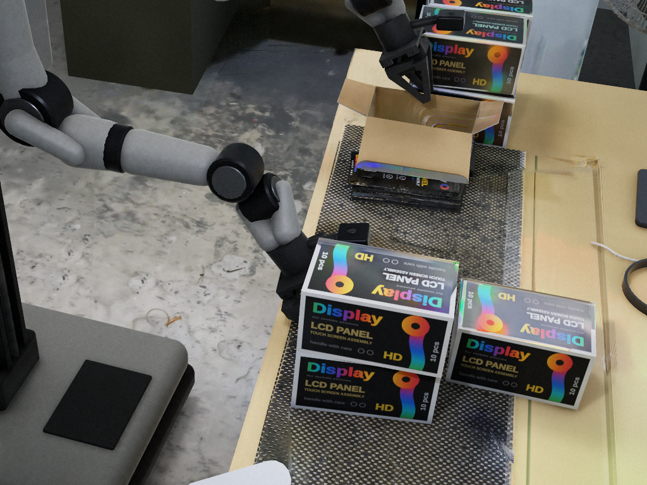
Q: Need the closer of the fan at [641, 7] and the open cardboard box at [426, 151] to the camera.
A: The open cardboard box
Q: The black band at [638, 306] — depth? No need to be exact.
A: 1.5 m
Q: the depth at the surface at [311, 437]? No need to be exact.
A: 1.3 m
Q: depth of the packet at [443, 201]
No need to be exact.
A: 1.6 m
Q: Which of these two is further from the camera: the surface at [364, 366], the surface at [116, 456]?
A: The surface at [116, 456]
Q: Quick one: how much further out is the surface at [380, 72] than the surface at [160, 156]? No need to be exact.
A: 0.7 m
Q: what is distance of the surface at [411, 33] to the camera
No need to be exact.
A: 1.6 m
